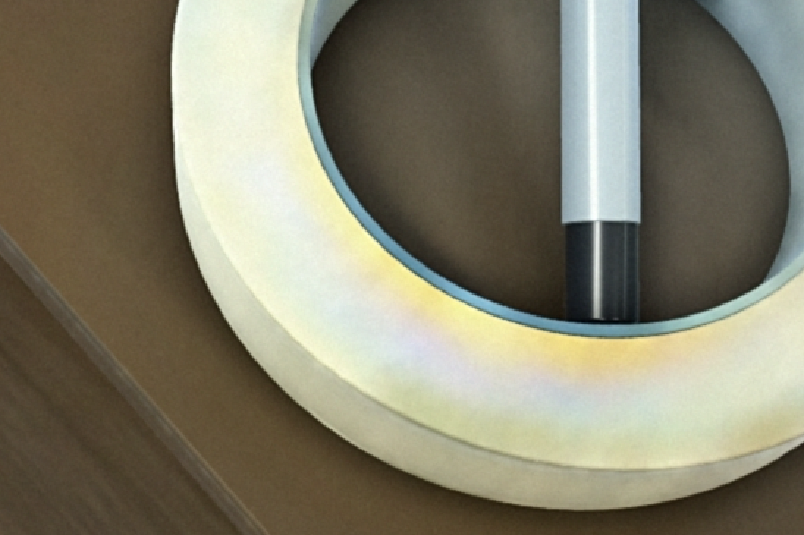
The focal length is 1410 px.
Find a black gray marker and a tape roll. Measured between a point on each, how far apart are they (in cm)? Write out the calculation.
Black gray marker: at (596, 150), depth ≈ 19.3 cm
Tape roll: at (256, 241), depth ≈ 18.3 cm
Offset across the image ≈ 4.8 cm
Depth offset = 19.3 - 18.3 = 1.0 cm
Total distance = √(offset across the image² + depth offset²) = √(4.8² + 1.0²) = 4.9 cm
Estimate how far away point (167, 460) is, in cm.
32.9
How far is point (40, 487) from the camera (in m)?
0.327
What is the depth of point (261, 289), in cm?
18.1
